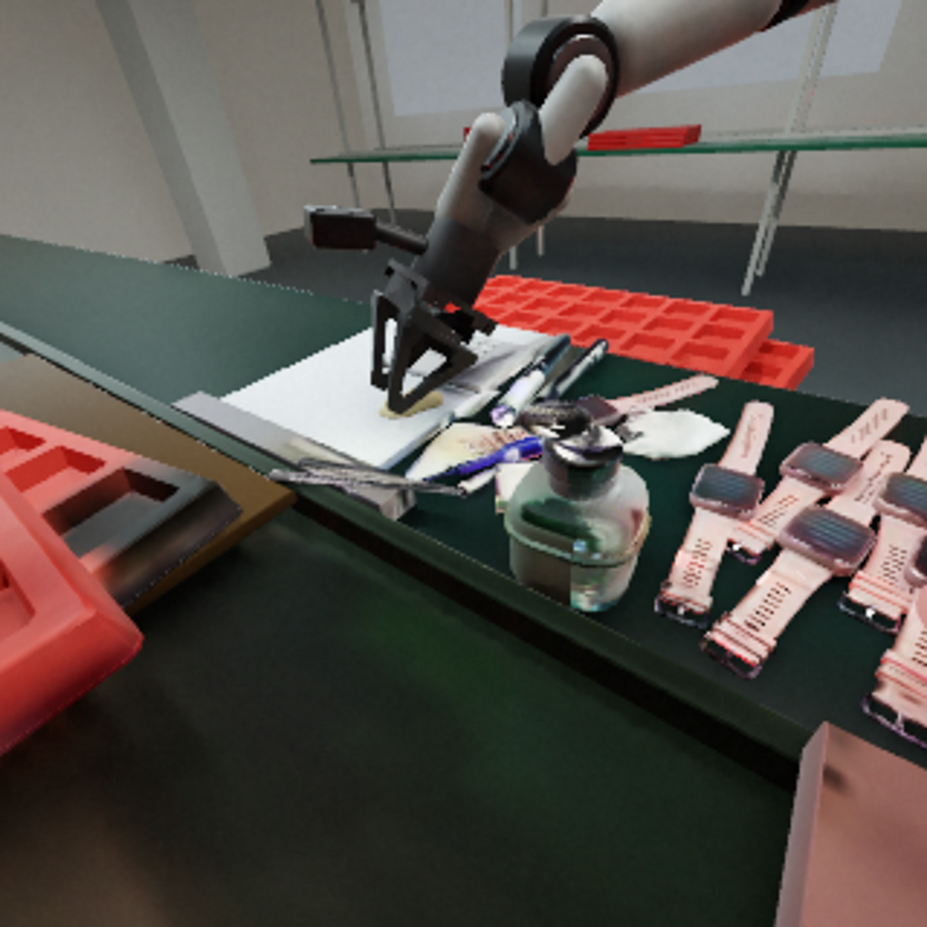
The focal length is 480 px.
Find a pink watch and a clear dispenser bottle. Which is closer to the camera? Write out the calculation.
Pink watch: at (734, 493), depth ≈ 30.1 cm
Clear dispenser bottle: at (601, 534), depth ≈ 22.0 cm
Comparison: 22.0 < 30.1
Closer: clear dispenser bottle
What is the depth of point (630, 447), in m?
0.361
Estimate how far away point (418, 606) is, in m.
0.264
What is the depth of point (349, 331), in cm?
62.0
